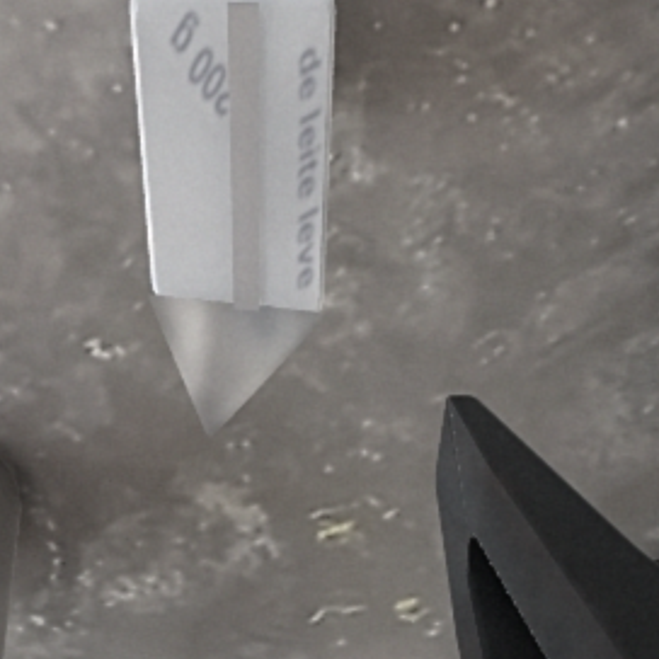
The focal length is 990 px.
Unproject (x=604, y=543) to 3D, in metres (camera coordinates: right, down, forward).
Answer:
(0.021, 0.016, 0.086)

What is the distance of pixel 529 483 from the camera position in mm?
95

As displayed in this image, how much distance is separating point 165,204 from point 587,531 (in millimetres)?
107

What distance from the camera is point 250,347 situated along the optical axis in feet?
0.638

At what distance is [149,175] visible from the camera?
6.72 inches

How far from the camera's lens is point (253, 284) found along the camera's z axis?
189 millimetres

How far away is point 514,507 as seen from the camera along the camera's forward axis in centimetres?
9.3

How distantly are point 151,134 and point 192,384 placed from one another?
2.01 inches

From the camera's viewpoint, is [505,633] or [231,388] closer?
[505,633]

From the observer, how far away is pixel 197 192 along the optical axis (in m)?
0.175

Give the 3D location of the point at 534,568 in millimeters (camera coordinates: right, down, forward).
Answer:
(16, 19, 89)

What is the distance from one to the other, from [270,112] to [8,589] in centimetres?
20.4

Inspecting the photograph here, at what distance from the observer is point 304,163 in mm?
178

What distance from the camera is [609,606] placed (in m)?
0.078

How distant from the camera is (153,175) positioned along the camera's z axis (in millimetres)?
171

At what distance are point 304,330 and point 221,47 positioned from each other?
61mm

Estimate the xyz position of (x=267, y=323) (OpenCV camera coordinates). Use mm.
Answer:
(-13, -2, 195)

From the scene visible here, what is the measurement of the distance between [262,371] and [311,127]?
0.165ft
